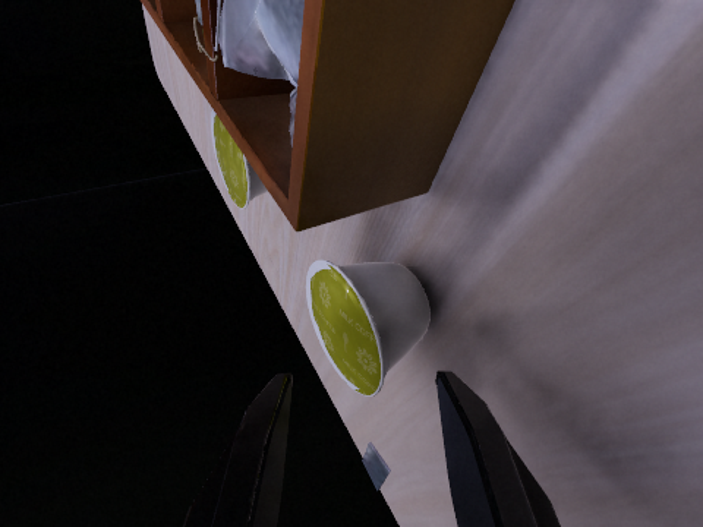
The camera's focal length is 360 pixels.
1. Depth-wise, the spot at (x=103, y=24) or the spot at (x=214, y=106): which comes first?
The spot at (x=214, y=106).
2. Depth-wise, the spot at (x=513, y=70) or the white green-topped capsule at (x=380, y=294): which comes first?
The spot at (x=513, y=70).
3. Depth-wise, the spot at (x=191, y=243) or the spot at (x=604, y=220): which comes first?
The spot at (x=604, y=220).
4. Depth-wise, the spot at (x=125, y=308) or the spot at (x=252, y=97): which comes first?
The spot at (x=252, y=97).
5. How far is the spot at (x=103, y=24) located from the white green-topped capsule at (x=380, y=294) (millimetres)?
1685 millimetres.
